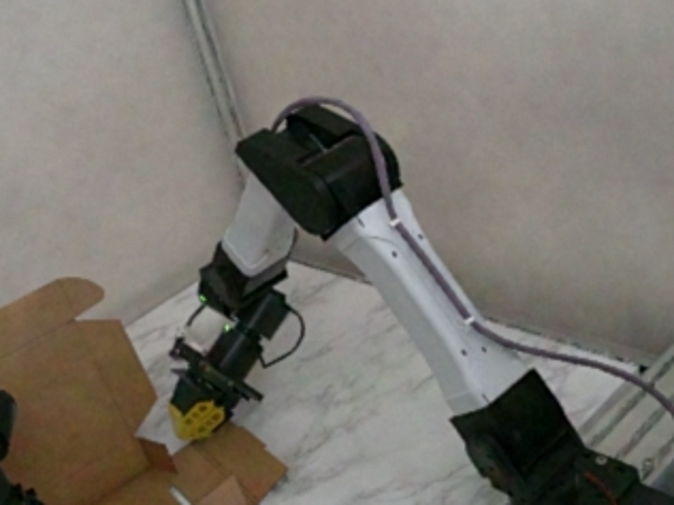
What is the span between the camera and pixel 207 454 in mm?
996

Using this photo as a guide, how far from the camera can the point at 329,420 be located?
3.310ft

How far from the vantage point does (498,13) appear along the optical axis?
0.964 metres

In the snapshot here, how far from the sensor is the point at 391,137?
3.884 feet

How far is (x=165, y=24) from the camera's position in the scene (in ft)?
4.297

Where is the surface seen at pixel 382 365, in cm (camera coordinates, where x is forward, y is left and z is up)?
(108.2, -5.5, -14.3)

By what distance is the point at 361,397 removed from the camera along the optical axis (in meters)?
1.034

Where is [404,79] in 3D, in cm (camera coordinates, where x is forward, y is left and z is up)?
(111.3, -8.2, 22.0)

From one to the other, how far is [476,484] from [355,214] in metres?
0.324

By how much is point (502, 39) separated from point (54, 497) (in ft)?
2.355

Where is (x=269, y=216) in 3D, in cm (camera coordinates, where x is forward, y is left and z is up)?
(85.3, 6.9, 3.6)

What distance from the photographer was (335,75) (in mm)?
1201

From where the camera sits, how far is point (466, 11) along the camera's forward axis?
3.256 ft

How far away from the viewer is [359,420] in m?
0.997
